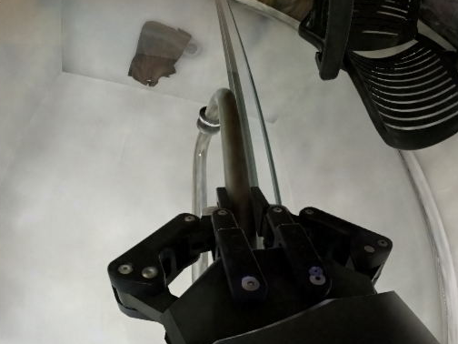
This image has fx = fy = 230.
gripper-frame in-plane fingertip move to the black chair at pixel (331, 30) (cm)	right by 24.7 and up by 22.4
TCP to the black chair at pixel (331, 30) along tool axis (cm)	25.9
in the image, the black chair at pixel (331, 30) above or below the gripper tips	above
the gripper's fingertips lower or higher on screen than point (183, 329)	higher
